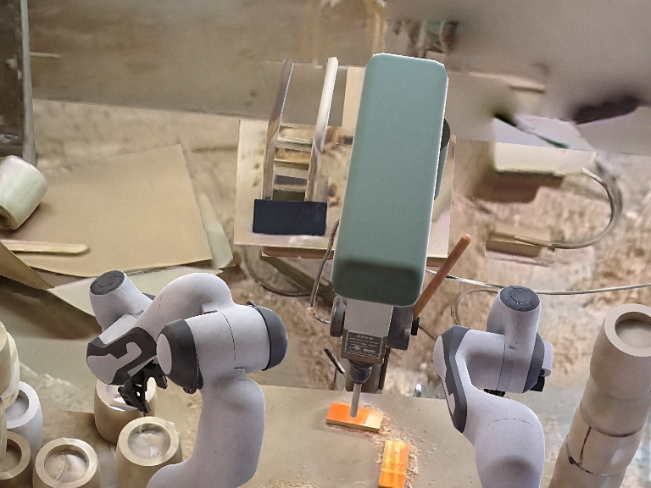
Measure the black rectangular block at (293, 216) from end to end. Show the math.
Actual size ≈ 15.8 cm
Edge pixels: (253, 215), (326, 218)
Size in pixels = √((326 - 253)² + (218 - 215)²) = 73 px
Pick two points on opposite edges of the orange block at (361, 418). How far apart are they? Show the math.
Actual size ≈ 11.0 cm
Edge pixels: (328, 412), (381, 422)
Size in pixels = √((381 - 328)² + (422 - 412)²) = 54 px
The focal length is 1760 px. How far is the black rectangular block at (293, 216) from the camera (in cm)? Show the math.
Depth = focal length · actual size / size in pixels = 1760 · 15.8 / 73 = 380.9 cm
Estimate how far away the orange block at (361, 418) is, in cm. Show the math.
Depth = focal length · actual size / size in pixels = 1760 · 11.0 / 54 = 358.5 cm
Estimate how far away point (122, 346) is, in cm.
309.7
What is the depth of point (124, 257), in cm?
417.6
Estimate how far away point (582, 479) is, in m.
3.497
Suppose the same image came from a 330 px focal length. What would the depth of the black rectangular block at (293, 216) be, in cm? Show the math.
Depth = focal length · actual size / size in pixels = 330 · 15.8 / 73 = 71.4 cm
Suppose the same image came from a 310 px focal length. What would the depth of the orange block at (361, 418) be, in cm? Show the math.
Depth = focal length · actual size / size in pixels = 310 · 11.0 / 54 = 63.1 cm
